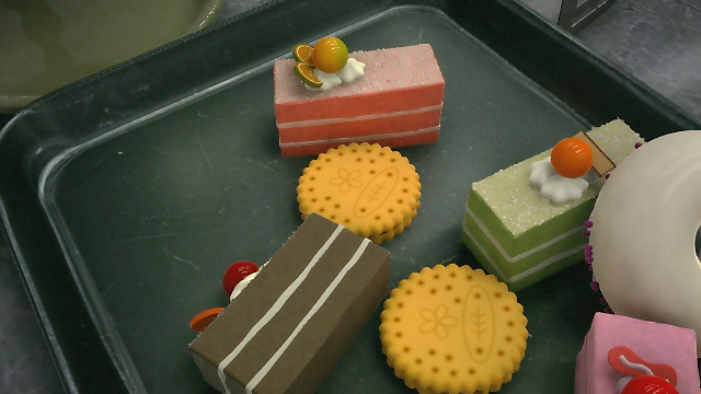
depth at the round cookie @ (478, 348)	22.4 cm
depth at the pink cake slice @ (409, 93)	27.8 cm
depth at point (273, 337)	21.7 cm
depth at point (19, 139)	29.5 cm
